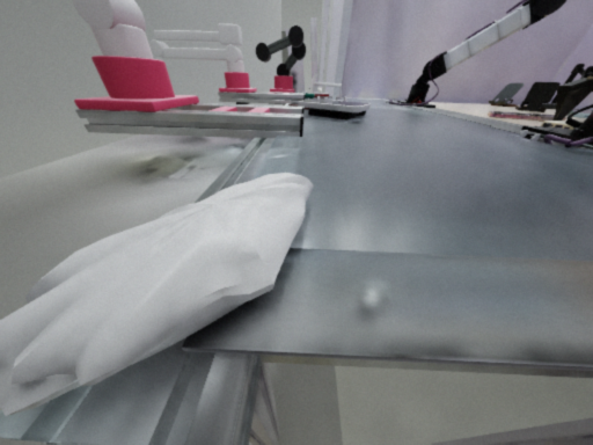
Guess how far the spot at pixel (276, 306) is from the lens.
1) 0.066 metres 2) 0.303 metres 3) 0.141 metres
1
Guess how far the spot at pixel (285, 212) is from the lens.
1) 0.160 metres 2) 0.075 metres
2
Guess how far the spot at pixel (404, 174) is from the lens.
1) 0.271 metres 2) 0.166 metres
2
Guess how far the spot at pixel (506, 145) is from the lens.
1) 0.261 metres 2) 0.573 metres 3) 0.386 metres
1
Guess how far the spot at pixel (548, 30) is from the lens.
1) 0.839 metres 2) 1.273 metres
1
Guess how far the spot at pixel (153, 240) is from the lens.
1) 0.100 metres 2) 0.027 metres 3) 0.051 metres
3
